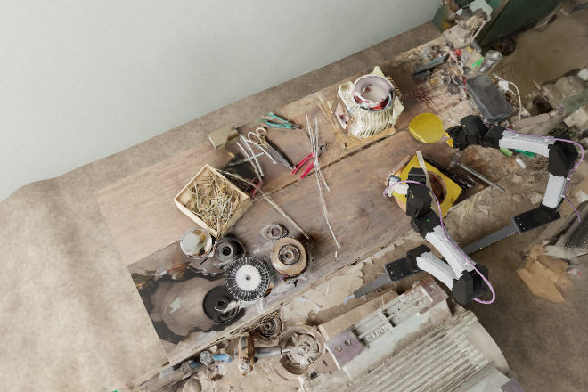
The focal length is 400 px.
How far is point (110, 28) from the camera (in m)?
1.876
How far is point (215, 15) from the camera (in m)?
2.124
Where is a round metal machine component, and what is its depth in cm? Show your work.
Location: (295, 260)
Opposite edges: (282, 237), (296, 279)
Apparent size = √((296 - 282)² + (279 - 237)²) = 44 px
Actual size ≈ 17.2 cm
Depth = focal length × actual size / apparent size = 400 × 17.2 / 44 = 156.4 cm
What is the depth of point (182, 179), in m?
1.712
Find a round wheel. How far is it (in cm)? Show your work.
Location: (252, 285)
Opposite edges: (233, 295), (264, 264)
Apparent size = √((264 - 233)² + (295 - 264)²) = 44 px
Actual size ≈ 16.0 cm
Depth = focal length × actual size / apparent size = 400 × 16.0 / 44 = 145.5 cm
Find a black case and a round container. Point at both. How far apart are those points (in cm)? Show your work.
Black case: at (491, 96), depth ≈ 186.1 cm
Round container: at (192, 240), depth ≈ 154.4 cm
Offset in the image plane ≈ 145.7 cm
Depth offset = 186.1 - 154.4 = 31.7 cm
Straight-line distance = √(offset in the image plane² + depth offset²) = √(145.7² + 31.7²) = 149.1 cm
